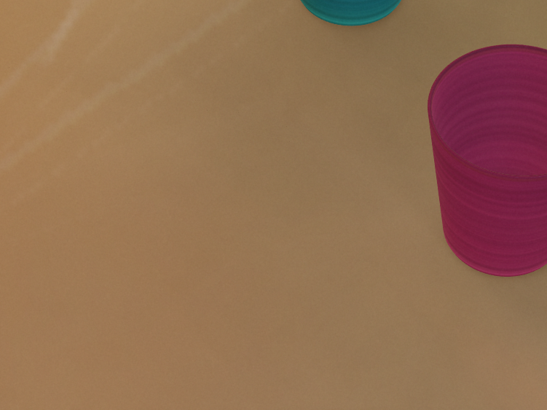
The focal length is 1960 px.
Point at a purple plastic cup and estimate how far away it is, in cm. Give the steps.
Location: (492, 118)
Endpoints: (459, 258), (543, 48)
Size in pixels = sqrt((543 - 459)^2 + (258 - 48)^2) = 226 px
Actual size: about 10.0 cm
Depth = focal length * actual size / size in pixels = 1960 * 10.0 / 226 = 86.7 cm
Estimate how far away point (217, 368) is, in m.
0.833
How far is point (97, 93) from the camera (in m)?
0.939
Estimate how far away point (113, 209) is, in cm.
89.1
